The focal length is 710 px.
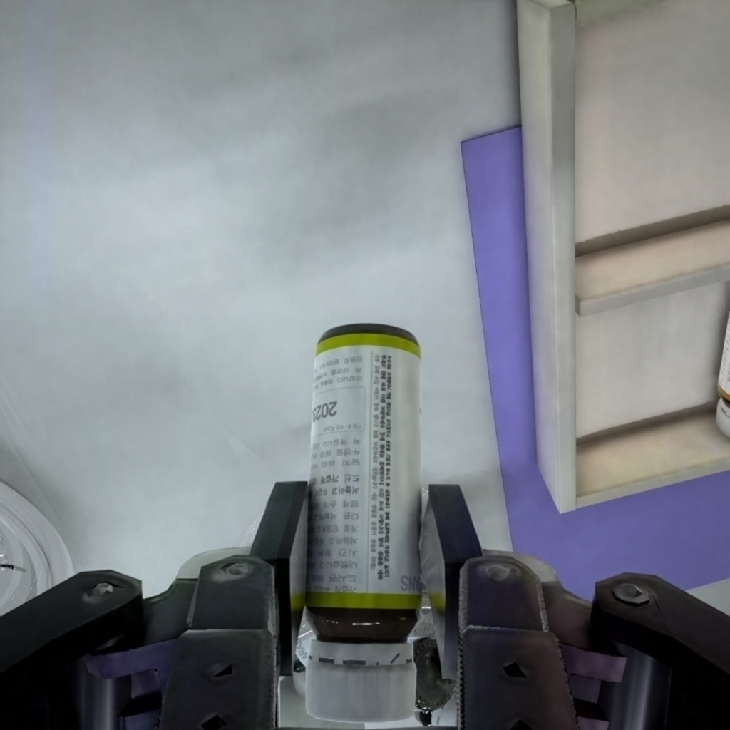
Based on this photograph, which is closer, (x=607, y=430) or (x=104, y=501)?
(x=104, y=501)

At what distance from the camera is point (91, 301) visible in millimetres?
224

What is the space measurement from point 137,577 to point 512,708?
0.253 metres

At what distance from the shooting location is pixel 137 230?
0.701 ft

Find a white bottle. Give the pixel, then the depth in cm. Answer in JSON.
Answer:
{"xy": [383, 559], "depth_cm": 13.7}

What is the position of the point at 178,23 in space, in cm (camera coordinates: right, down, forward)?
(-4.8, -8.9, 18.5)

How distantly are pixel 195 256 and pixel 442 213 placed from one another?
0.260ft

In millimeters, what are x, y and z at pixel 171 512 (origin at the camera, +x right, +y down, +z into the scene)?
(-75, 58, 278)

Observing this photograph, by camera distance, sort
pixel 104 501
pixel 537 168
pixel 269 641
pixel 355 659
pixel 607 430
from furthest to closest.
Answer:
pixel 607 430 → pixel 104 501 → pixel 537 168 → pixel 355 659 → pixel 269 641

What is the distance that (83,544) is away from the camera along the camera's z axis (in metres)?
0.279

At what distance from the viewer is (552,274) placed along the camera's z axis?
0.215 m

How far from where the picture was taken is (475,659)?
81mm

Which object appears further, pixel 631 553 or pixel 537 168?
pixel 631 553

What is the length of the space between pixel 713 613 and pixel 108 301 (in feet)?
0.619

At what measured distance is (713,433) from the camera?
11.31 inches

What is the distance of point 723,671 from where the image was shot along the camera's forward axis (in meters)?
0.086

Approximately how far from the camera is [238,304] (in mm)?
233

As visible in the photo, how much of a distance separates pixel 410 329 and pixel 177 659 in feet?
0.592
